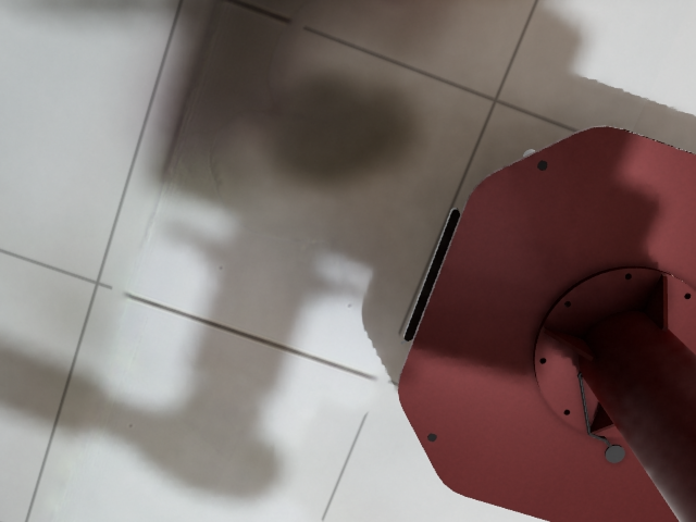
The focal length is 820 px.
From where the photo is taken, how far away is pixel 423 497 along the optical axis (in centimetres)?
147.5

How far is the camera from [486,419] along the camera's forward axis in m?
1.166

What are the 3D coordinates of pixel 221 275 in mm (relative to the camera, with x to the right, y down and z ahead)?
(-208, 24, 1355)

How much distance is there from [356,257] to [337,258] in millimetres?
30

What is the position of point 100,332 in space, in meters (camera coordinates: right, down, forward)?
(-0.415, 0.119, 1.382)

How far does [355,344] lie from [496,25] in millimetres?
559

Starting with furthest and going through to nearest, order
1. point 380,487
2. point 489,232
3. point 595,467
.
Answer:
point 380,487, point 595,467, point 489,232

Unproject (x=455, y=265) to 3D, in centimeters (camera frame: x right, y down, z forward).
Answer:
(14.3, 0.7, 110.2)

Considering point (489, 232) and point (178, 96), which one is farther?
point (178, 96)

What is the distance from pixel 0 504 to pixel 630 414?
1116mm

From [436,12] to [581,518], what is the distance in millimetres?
781

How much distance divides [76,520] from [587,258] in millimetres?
1011

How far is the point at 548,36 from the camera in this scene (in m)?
1.251

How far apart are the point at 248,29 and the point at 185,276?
1.339 feet

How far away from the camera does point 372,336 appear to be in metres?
1.388

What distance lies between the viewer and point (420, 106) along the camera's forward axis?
128.0 centimetres

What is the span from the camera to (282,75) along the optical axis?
1.265 metres

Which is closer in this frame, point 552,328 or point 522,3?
point 552,328

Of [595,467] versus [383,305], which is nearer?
[595,467]

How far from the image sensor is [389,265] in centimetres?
135.3

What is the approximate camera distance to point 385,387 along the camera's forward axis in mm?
1414

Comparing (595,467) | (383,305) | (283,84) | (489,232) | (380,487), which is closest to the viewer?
(489,232)

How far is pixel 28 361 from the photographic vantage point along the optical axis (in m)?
1.396
